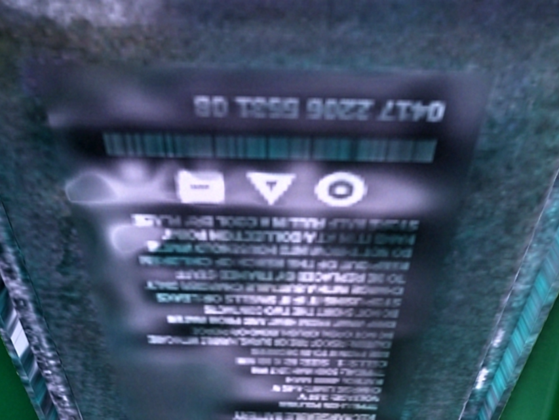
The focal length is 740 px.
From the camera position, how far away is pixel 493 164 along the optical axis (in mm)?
77

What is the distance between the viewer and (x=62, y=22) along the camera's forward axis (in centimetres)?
6.6

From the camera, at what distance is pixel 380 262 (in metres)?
0.09

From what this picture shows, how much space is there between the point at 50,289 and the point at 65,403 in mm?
36

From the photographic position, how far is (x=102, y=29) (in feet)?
0.22

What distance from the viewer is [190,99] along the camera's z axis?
0.07 metres

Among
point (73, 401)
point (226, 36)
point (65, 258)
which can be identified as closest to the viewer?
point (226, 36)

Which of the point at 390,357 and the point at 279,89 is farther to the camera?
the point at 390,357

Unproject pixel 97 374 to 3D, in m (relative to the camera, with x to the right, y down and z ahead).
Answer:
(-0.027, 0.024, 0.108)

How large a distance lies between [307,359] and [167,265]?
1.06 inches

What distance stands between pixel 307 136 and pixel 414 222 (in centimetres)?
1.8

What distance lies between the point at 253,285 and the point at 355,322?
0.01 m

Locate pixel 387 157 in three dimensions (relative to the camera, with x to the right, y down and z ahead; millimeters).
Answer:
(11, -5, 77)

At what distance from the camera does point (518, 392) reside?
5.03 inches

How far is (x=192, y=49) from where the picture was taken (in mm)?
67

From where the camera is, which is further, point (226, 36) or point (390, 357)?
point (390, 357)

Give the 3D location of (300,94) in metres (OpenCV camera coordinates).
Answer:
(0.002, -0.011, 0.071)

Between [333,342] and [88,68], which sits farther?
[333,342]

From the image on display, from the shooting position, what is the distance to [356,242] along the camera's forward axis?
0.09 metres

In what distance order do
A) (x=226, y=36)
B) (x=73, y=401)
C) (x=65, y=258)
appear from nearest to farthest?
(x=226, y=36)
(x=65, y=258)
(x=73, y=401)

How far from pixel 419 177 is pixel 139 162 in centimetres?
2.9

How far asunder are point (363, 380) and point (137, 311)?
3.5 cm

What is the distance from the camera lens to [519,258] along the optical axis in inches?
3.46
